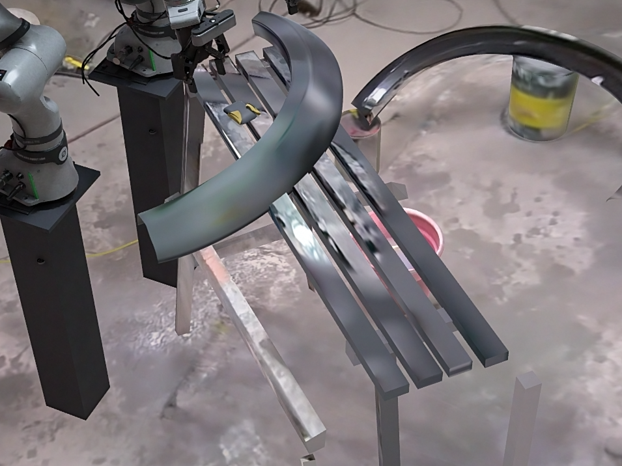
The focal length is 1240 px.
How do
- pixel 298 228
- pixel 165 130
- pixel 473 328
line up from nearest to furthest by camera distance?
pixel 473 328
pixel 298 228
pixel 165 130

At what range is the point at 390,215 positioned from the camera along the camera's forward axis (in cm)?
274.2

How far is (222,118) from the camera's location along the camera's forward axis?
2992mm

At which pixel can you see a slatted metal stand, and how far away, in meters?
(361, 278), 2.598 meters

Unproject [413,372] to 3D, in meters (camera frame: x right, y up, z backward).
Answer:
(0.200, -0.271, -2.411)

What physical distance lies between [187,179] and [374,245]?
0.842 metres

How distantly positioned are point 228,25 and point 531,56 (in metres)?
1.742

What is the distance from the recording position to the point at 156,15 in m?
3.208

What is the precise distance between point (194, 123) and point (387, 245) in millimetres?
792

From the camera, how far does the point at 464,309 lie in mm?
2536

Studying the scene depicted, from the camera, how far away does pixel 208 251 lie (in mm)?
3229

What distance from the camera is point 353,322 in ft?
8.224

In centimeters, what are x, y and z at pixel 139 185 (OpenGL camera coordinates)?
(-50.1, 14.0, -363.4)

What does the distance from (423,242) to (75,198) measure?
0.872 metres

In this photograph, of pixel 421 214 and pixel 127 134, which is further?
pixel 421 214

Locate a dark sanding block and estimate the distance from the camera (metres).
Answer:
(249, 114), 2.982 metres

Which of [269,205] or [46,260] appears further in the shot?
[46,260]

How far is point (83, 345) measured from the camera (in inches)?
132.34

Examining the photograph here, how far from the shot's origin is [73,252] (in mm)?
3161
